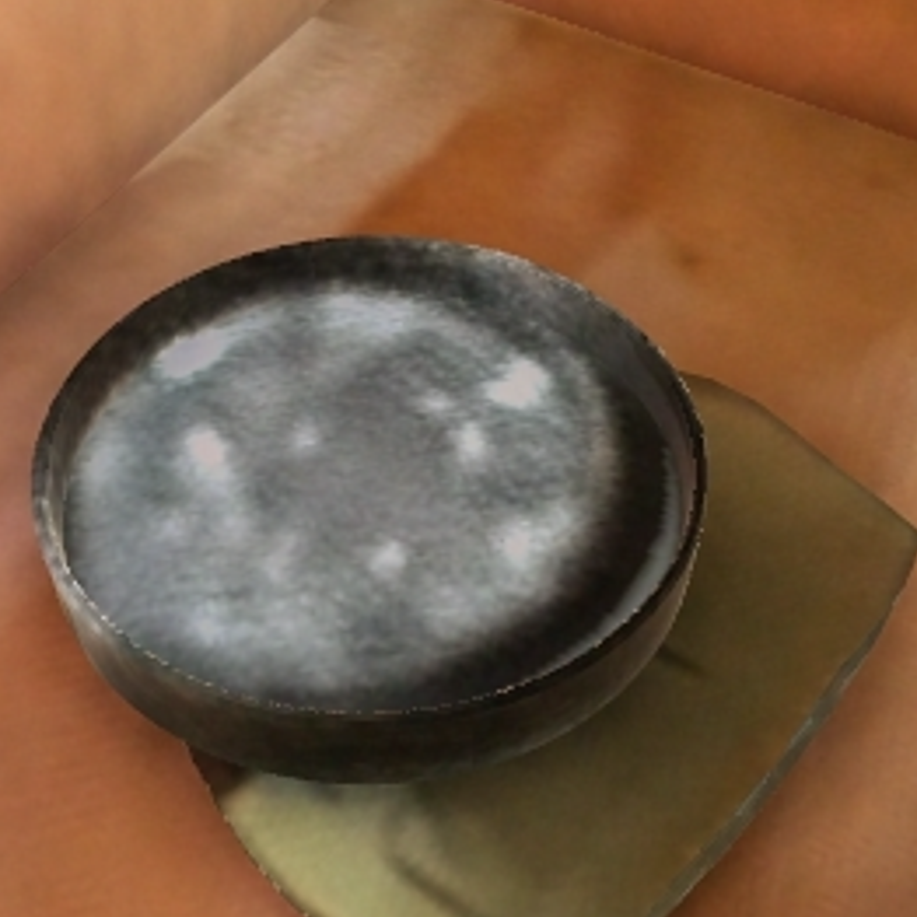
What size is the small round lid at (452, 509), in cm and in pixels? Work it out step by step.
Real size: about 9.2 cm
Opposite edges: (31, 509), (707, 509)
Apparent size = 707 - 31 = 676 px
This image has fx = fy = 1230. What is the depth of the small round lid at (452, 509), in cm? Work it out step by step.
Depth = focal length * real size / apparent size = 1230 * 9.2 / 676 = 16.7 cm
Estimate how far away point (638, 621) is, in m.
0.153
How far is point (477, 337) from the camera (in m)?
0.202
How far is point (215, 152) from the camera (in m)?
0.241
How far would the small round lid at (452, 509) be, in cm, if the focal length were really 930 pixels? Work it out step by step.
Depth = focal length * real size / apparent size = 930 * 9.2 / 676 = 12.7 cm
